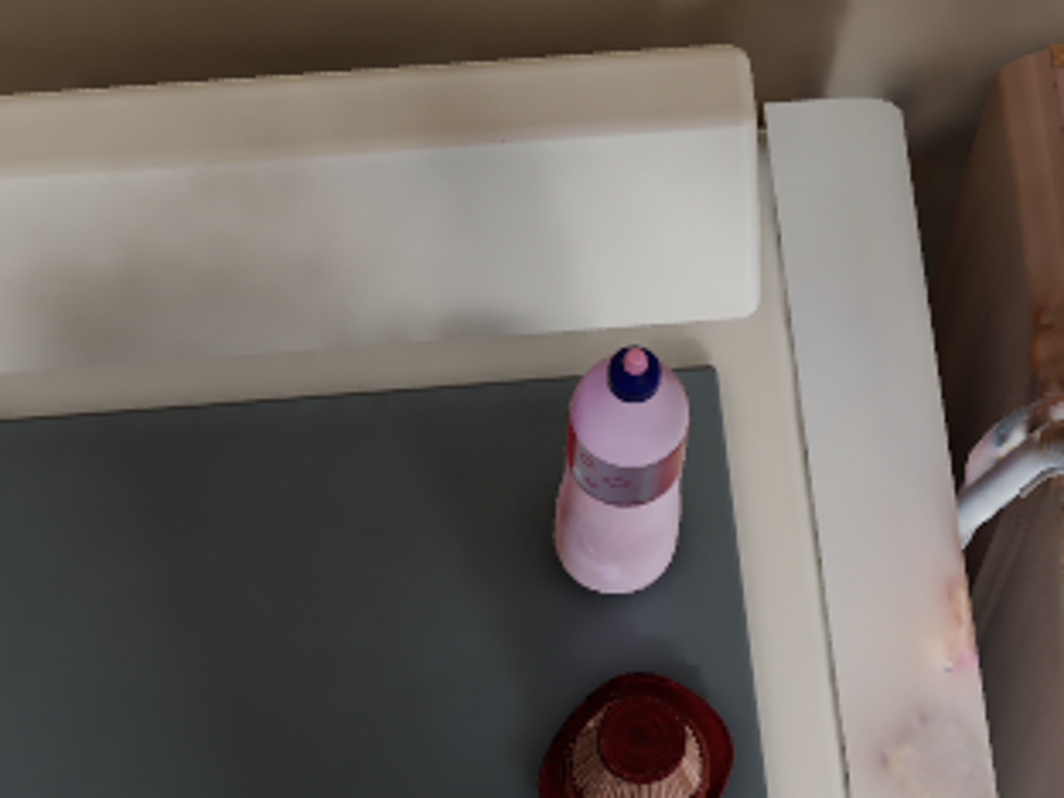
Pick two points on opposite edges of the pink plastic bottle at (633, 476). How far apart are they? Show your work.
True size ≈ 5.7 cm
Edge pixels: (566, 469), (677, 481)
Apparent size = √((677 − 566)² + (481 − 469)²) = 112 px
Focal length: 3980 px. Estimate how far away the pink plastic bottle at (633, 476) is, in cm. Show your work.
Depth = focal length × true size ÷ apparent size = 3980 × 5.7 ÷ 112 = 202.6 cm
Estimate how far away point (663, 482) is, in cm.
203.0
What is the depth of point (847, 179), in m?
2.266
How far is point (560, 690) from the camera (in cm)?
214.9
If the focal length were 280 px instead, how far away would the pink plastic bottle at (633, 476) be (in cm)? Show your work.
Depth = focal length × true size ÷ apparent size = 280 × 5.7 ÷ 112 = 14.2 cm
